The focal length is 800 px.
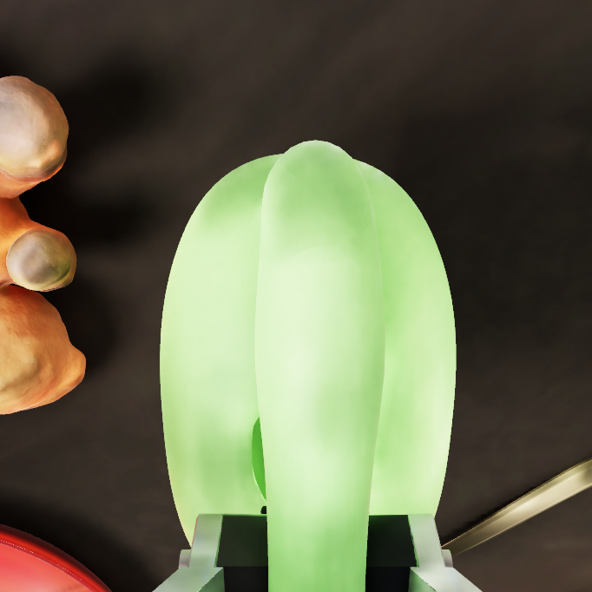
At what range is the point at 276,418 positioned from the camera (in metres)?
0.121

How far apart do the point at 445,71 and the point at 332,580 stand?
0.207 m

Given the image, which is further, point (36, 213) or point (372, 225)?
point (36, 213)

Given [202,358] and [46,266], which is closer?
[202,358]

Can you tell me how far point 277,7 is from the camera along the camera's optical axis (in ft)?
0.909

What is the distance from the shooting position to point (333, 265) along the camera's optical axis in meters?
0.118

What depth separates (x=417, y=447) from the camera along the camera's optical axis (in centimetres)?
16.9

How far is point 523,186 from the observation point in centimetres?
30.2

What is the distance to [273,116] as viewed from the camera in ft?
0.956

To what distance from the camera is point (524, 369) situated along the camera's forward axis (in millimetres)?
333

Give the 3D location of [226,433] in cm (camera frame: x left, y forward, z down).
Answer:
(1.4, 16.5, 2.9)

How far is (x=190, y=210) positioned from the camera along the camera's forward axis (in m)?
0.305

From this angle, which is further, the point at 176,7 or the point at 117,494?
the point at 117,494

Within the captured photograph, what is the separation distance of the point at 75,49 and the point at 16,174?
0.059m

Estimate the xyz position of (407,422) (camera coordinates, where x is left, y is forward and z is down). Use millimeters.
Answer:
(-23, 165, 26)

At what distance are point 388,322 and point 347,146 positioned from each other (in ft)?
0.491

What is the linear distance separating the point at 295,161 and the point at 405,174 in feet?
0.570
